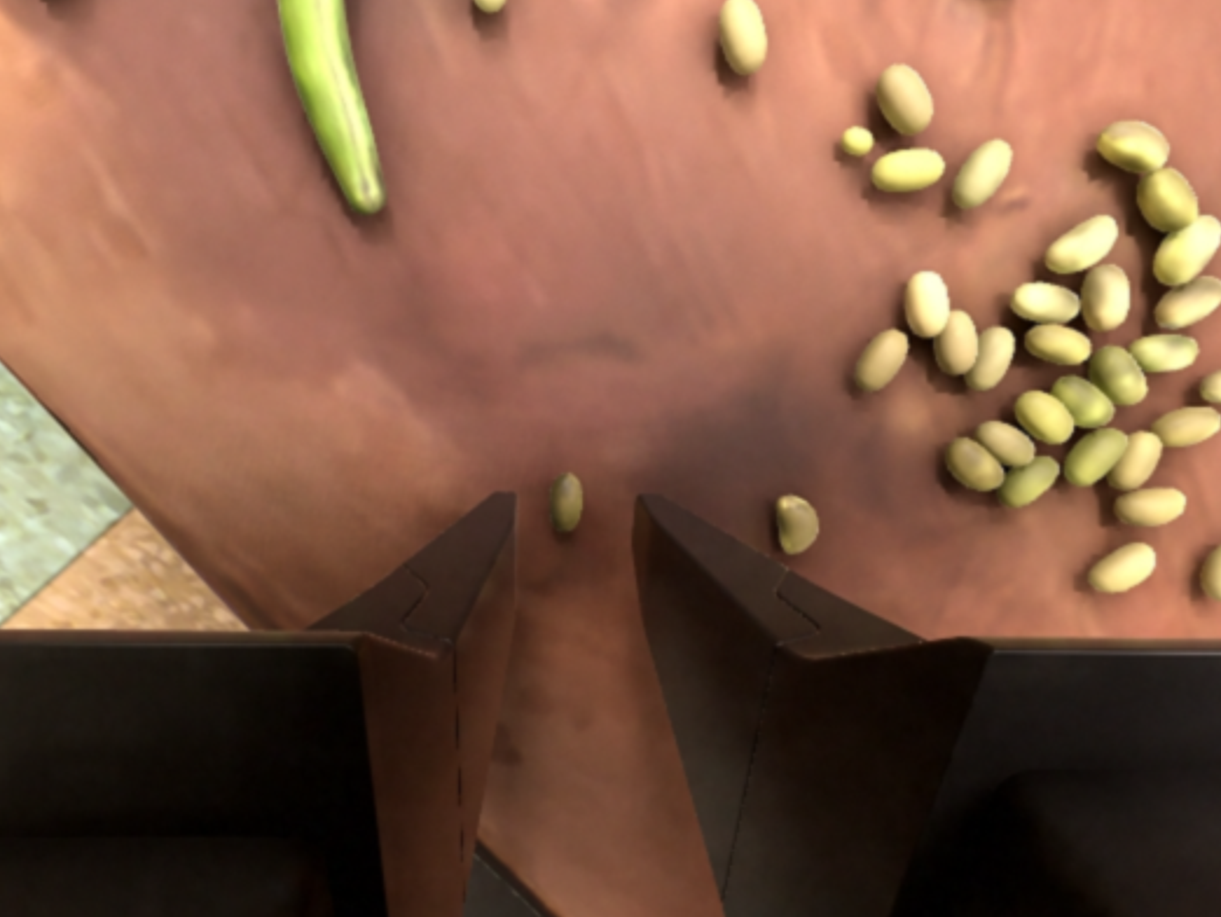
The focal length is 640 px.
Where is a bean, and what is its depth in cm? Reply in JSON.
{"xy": [1109, 302], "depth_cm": 11.2}
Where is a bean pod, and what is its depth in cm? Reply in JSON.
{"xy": [342, 132], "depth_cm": 10.1}
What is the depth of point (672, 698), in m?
0.088
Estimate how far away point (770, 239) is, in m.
0.114
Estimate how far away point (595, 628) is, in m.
0.129
